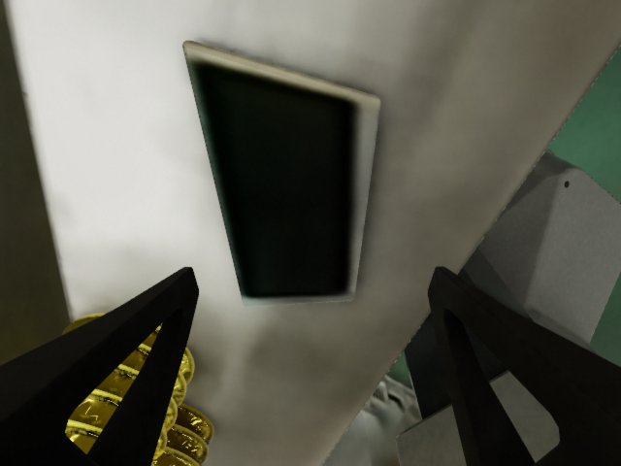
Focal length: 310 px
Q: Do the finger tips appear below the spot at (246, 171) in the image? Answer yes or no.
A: yes
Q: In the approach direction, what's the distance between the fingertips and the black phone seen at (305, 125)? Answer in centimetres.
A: 6 centimetres
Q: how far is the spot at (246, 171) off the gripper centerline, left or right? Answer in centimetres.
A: 3 centimetres to the left
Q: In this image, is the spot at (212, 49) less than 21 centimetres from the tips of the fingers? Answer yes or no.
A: yes
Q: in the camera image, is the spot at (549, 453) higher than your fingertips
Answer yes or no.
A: no
